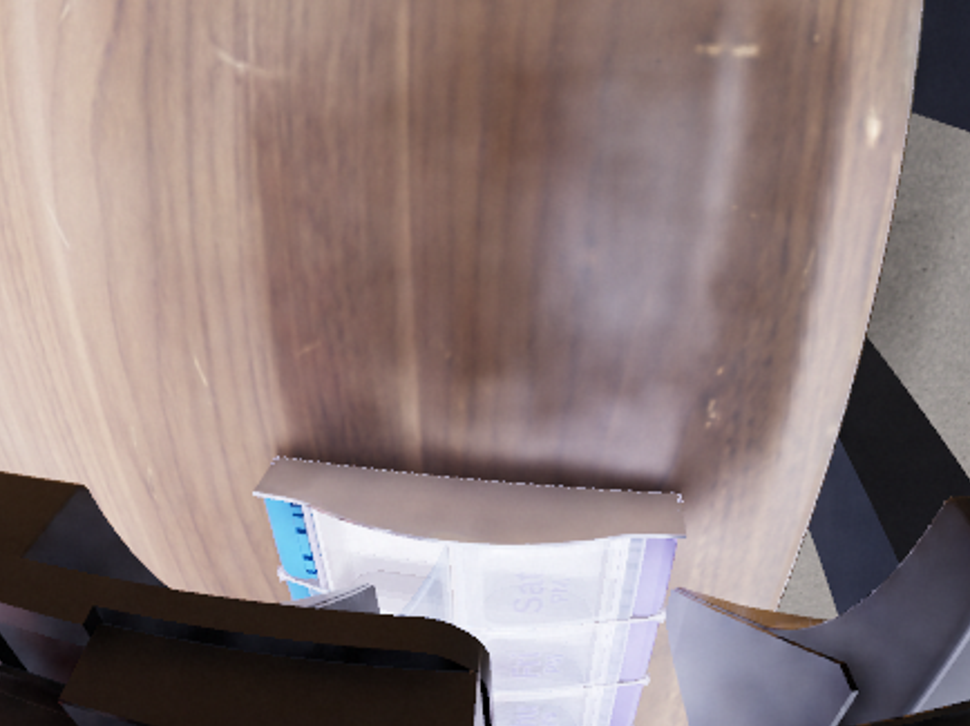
The axial distance from the jaws to the surface at (591, 501) is 2 centimetres.
To touch the surface at (606, 175), the robot must shift its gripper 2 centimetres right, 10 centimetres up and 3 centimetres forward.
Aligning the claw with the surface at (186, 94) in the gripper's frame takes 8 centimetres left and 12 centimetres up.
Relative to my fingers, the surface at (591, 501) is on my right.
Along the gripper's pointing direction, the surface at (186, 94) lies ahead of the fingertips by 4 centimetres.
